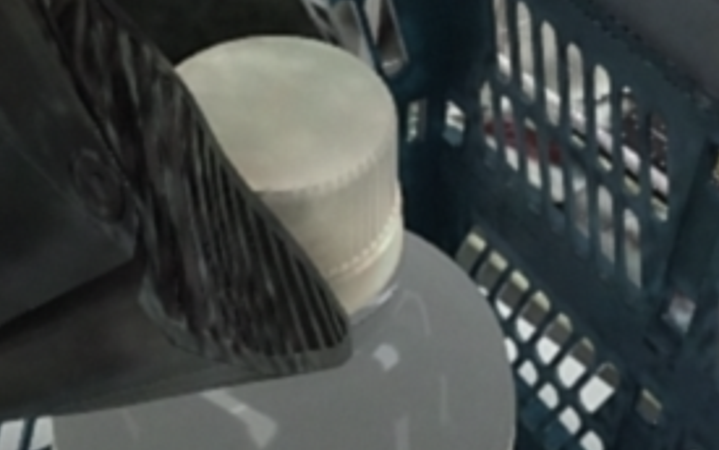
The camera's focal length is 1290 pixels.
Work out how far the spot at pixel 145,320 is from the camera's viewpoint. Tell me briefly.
0.099 meters.
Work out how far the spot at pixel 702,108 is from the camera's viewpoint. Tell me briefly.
0.345 meters.
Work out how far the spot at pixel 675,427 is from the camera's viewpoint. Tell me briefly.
0.404 meters.
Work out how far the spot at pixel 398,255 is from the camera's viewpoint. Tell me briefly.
0.155 meters.
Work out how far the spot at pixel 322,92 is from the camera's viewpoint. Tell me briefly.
0.147 meters.
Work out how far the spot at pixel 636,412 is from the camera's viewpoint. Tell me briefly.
0.427 meters.
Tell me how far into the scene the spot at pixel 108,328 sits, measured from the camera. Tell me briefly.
The camera is 0.100 meters from the spot at pixel 108,328.
